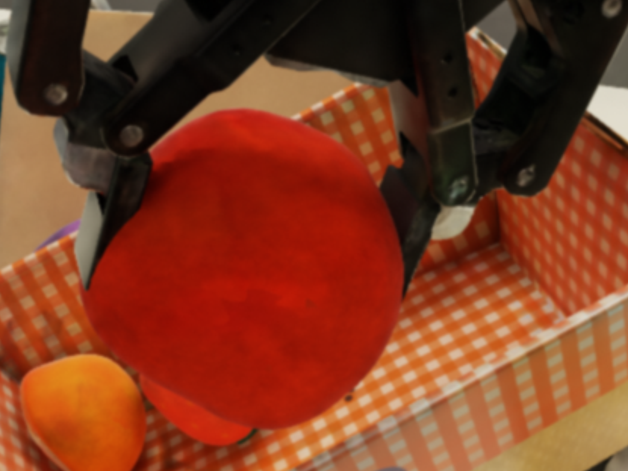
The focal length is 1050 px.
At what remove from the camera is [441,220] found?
0.27 metres

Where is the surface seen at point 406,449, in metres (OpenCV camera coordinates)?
(0.027, 0.063, 0.312)

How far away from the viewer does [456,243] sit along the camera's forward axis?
47.9cm

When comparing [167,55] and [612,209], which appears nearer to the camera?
[167,55]

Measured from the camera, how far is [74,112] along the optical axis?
225 millimetres

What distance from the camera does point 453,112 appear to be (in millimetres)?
245

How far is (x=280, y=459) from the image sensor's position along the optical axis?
42.7 centimetres

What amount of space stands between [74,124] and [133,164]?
0.02m

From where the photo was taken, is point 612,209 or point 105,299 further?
point 612,209

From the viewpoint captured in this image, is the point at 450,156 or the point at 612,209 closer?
the point at 450,156

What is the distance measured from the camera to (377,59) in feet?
0.79

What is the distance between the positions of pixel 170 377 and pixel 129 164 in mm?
51

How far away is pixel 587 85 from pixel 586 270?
0.15 meters

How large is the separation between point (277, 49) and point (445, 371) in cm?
23.2

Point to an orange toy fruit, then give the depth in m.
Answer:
[87, 441], 0.411 m

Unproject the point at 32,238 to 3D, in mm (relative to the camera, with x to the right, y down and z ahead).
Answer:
(-151, 2, 563)

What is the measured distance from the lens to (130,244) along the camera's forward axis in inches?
9.30

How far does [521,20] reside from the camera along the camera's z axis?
0.879 ft
